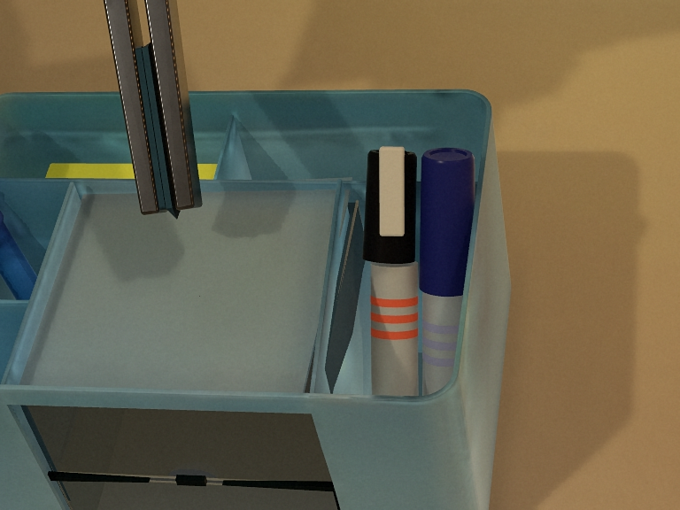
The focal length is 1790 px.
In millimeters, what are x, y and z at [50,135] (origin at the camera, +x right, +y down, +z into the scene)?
(-112, -46, 692)

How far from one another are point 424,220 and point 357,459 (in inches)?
3.37

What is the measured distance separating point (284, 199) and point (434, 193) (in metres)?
0.06

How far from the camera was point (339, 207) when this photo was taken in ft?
2.01

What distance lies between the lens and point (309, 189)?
628 millimetres

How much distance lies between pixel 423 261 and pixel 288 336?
2.28 inches

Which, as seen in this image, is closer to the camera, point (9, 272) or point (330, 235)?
point (330, 235)

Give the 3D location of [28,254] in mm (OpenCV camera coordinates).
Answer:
(-118, 0, 680)

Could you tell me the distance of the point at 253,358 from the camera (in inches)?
22.83

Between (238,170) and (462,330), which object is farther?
(238,170)

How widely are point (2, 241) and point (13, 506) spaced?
97 mm

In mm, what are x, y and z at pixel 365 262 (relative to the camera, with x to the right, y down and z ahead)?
(9, 3, 642)

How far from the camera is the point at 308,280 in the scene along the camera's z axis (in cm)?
59.9

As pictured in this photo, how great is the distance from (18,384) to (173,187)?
0.277 ft

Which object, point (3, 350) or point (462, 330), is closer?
point (462, 330)

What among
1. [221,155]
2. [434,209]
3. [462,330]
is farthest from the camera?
[221,155]

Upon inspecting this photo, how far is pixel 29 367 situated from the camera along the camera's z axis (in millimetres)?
595

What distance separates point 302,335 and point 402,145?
11.4 cm

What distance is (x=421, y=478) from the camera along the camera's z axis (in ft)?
1.91

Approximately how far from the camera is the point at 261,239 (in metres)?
0.62

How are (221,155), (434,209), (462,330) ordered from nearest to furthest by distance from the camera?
1. (462,330)
2. (434,209)
3. (221,155)

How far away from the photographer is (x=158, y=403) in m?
0.57

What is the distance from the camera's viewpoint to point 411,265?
61.3 centimetres
